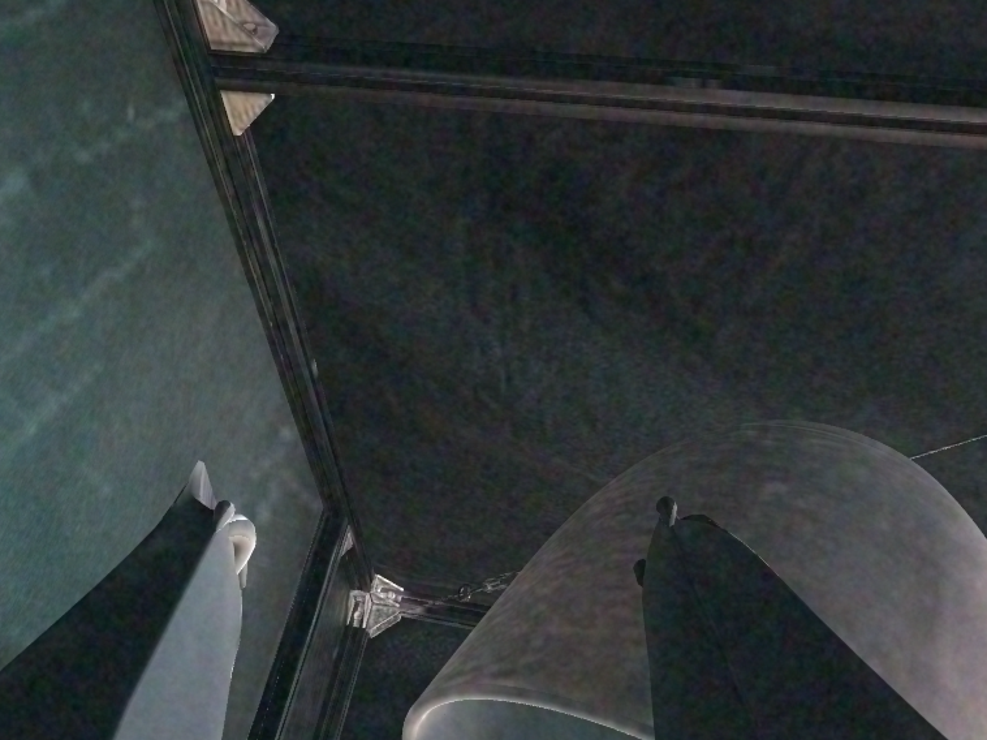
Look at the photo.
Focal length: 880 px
The approach depth from the fingertips to the spot at (x=46, y=623) is about 169mm.
Along where the gripper points, the separation between its tips and the spot at (x=495, y=249) is 396mm.
Relative to the jaws, the side-to-side position of the spot at (x=495, y=249) is 24mm to the right.
